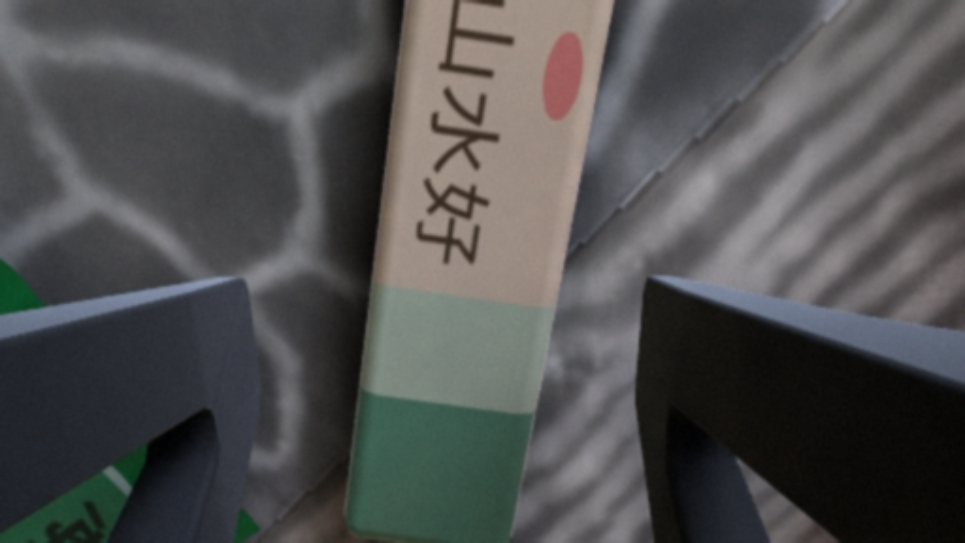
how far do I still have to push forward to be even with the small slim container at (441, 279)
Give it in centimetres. 0.8 centimetres.
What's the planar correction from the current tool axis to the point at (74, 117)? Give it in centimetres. Left by 4.2 centimetres / up by 1.7 centimetres.
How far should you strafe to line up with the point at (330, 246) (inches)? Left by 0.6 inches.
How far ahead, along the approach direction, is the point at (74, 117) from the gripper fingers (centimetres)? 2.1 centimetres.
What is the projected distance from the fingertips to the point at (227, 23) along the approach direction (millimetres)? 22 millimetres.
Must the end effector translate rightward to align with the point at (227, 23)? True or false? False.
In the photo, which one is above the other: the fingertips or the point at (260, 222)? The point at (260, 222).
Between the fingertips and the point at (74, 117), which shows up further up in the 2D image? The point at (74, 117).
